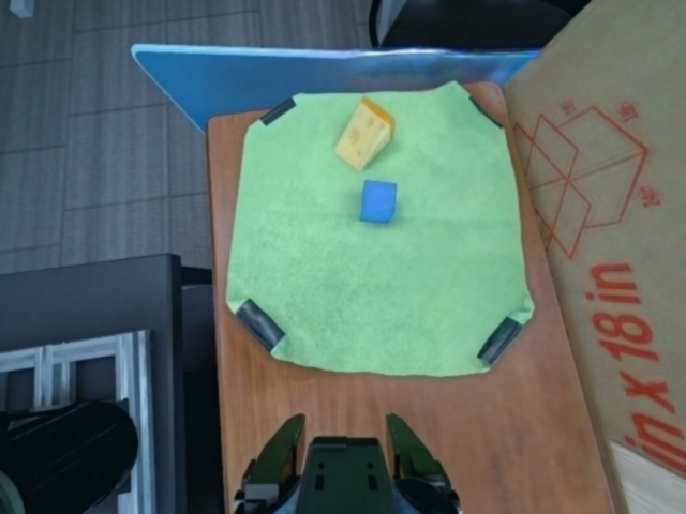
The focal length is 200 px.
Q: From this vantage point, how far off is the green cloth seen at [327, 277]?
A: roughly 19.8 cm
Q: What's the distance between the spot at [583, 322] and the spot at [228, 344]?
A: roughly 32.7 cm
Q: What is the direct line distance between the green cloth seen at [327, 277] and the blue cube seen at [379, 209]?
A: roughly 8.1 cm
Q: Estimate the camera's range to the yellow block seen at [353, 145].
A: roughly 20.5 cm
